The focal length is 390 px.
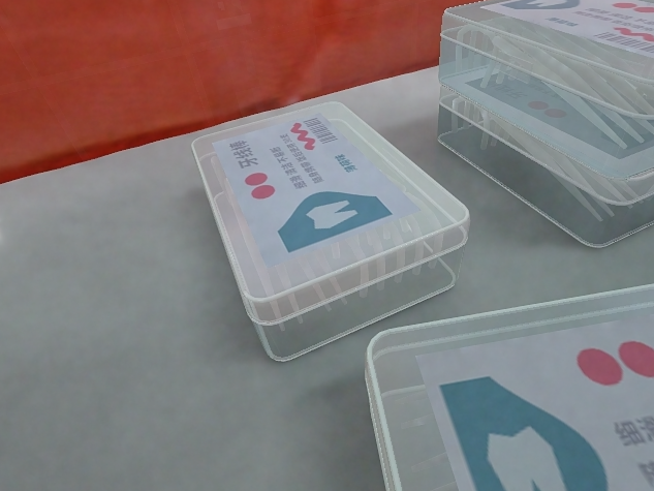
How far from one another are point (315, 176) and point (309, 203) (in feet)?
0.040

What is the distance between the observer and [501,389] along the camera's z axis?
0.199 ft

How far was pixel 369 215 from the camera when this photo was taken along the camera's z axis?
0.306 ft

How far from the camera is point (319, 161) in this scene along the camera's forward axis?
0.371ft

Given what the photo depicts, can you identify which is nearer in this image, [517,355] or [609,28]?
[517,355]

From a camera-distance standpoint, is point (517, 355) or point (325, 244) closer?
point (517, 355)

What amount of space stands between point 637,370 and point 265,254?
70mm

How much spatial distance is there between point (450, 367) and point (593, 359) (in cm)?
2.3

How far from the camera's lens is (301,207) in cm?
9.8

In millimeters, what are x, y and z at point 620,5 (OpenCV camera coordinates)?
(89, -73, 114)

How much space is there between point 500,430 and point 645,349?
0.096ft

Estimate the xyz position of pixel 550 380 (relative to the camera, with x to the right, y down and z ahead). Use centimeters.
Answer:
(3.5, 2.1, 6.1)

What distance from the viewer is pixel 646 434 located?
0.054 metres

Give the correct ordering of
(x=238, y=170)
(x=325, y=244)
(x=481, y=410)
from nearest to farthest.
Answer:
(x=481, y=410)
(x=325, y=244)
(x=238, y=170)

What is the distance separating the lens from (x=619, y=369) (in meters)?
0.061

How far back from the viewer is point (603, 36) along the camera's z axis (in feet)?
0.315

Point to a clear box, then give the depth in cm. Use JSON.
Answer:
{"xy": [376, 232], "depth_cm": 8.9}

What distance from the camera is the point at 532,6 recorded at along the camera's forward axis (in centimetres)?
12.1
